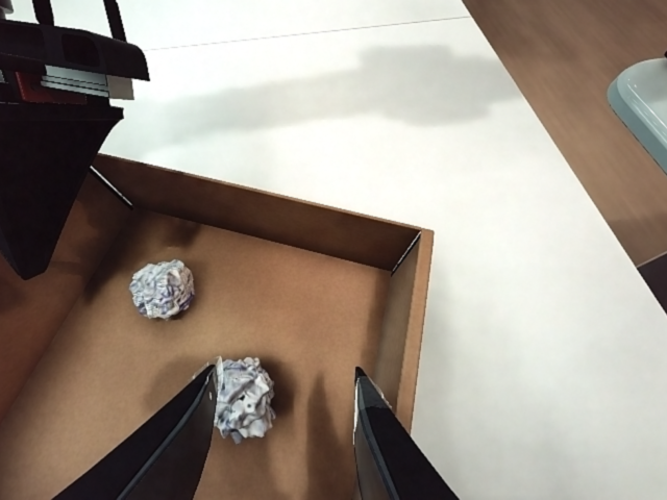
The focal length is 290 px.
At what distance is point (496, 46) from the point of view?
1.555 meters

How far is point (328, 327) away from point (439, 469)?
0.292ft

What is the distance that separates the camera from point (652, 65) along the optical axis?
1.024 ft

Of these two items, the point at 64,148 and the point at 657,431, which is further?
the point at 657,431

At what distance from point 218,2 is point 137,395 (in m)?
0.403

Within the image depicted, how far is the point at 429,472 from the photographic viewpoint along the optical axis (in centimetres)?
6.4

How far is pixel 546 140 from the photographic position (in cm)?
25.4

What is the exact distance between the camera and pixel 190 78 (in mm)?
266

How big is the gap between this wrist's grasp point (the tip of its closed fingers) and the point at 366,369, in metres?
0.079

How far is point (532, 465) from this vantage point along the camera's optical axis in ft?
0.515

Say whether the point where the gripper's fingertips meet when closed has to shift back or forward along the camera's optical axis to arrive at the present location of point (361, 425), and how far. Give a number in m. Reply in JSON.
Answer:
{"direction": "back", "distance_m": 0.021}

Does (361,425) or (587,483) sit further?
(587,483)

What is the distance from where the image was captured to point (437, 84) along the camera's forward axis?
277mm

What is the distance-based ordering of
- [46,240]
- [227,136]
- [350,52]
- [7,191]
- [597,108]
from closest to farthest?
[7,191] → [46,240] → [227,136] → [350,52] → [597,108]

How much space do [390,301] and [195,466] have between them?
0.122m

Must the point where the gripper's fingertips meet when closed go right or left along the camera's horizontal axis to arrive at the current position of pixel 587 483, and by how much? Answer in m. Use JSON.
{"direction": "right", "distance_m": 0.142}

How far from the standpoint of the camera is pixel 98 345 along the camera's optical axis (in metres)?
0.161

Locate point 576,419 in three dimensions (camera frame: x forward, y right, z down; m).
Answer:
(0.168, 0.129, 0.091)

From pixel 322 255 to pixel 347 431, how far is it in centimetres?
10.2

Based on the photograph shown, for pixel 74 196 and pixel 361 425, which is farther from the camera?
pixel 74 196

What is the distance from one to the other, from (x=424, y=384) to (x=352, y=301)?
0.061m

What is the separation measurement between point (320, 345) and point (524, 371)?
0.118m

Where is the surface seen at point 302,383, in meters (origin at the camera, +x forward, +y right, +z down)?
(0.161, -0.019, 0.075)

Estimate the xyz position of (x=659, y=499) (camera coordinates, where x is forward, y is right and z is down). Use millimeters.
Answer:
(156, 157, 122)

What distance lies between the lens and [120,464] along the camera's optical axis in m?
0.059

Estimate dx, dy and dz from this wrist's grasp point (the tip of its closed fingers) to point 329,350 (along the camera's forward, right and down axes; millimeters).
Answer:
(70, 14, 14)

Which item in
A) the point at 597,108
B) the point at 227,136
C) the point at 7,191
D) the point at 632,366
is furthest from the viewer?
the point at 597,108
